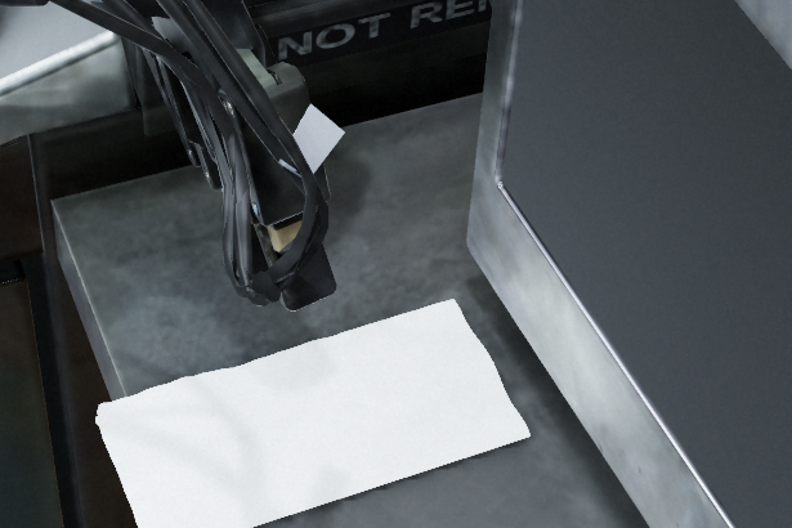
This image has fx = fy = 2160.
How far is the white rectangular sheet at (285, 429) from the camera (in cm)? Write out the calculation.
True size ≈ 15.7 cm
Opposite edges: (122, 483), (493, 362)
Size in the image = √((493 - 122)² + (483 - 362)²) = 390 px
Depth = focal length × true size / size in the image = 2160 × 15.7 / 390 = 87.0 cm
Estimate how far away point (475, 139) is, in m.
0.966
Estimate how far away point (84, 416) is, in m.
1.070
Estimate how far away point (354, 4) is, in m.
0.920
